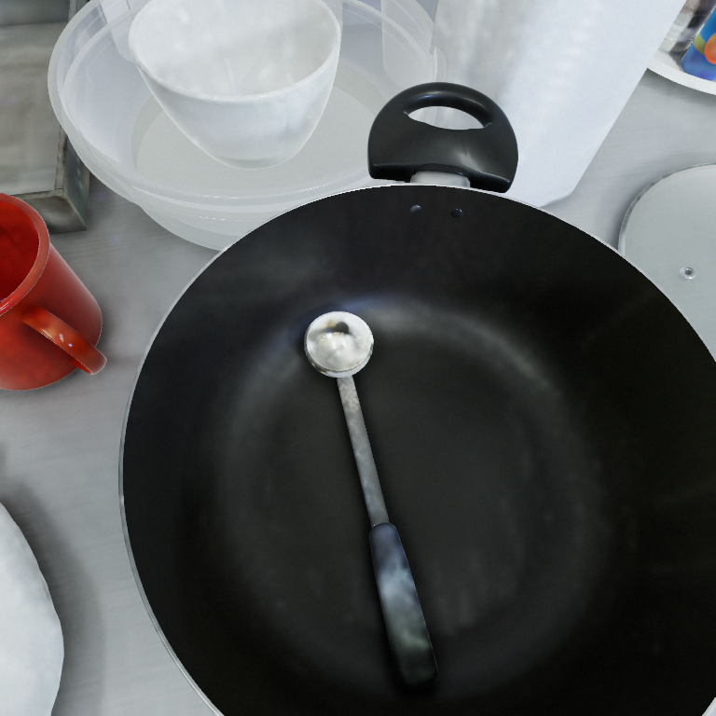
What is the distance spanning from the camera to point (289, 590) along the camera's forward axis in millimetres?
244

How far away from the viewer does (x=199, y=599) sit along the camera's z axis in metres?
0.201

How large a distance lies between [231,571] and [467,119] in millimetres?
318

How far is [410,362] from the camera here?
0.307m

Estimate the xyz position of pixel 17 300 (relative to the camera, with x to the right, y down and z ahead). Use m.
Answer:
(-0.163, -0.027, 0.226)

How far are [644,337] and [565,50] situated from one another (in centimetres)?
16.0

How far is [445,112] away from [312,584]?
0.318 metres

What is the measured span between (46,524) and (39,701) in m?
0.085

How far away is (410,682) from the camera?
21.7cm

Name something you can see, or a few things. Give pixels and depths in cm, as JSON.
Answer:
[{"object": "metal scoop", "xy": [416, 664], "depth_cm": 22.1}]

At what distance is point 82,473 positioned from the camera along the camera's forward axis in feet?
0.883

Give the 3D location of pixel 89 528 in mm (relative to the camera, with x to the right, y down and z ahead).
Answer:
(-146, 93, 257)

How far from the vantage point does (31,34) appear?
435 millimetres

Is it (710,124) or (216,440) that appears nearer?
(216,440)

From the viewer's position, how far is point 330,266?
27.8 centimetres

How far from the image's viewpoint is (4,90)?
40.0cm

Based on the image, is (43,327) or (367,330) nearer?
(43,327)

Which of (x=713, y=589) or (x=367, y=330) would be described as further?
(x=367, y=330)
